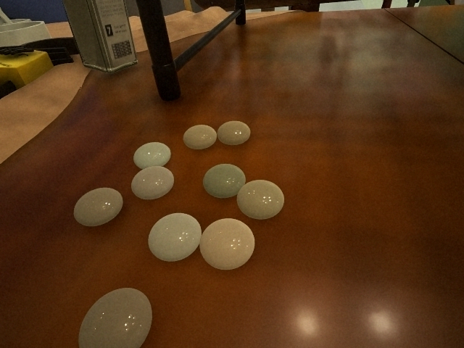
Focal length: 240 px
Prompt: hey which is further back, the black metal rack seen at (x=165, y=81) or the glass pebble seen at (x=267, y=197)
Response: The black metal rack.

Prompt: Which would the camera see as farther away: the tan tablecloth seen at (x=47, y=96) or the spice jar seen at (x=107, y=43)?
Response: The spice jar.

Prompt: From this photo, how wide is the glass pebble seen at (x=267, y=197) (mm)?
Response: 18 millimeters.

